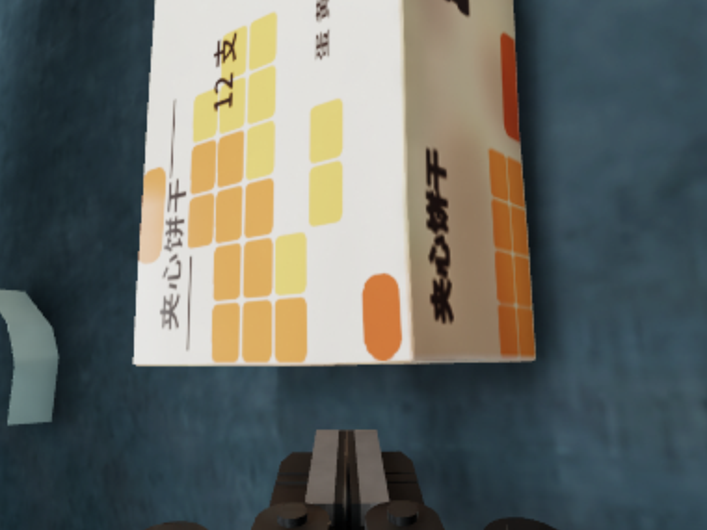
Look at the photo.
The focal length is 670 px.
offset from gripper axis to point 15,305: 0.149 m to the left, 0.008 m up
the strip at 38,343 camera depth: 0.291 m
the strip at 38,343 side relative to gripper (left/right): left
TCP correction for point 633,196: 0.065 m to the right, 0.062 m up
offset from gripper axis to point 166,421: 0.064 m to the left, 0.021 m down
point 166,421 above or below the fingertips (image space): above
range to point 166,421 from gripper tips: 0.118 m
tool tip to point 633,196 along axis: 0.010 m
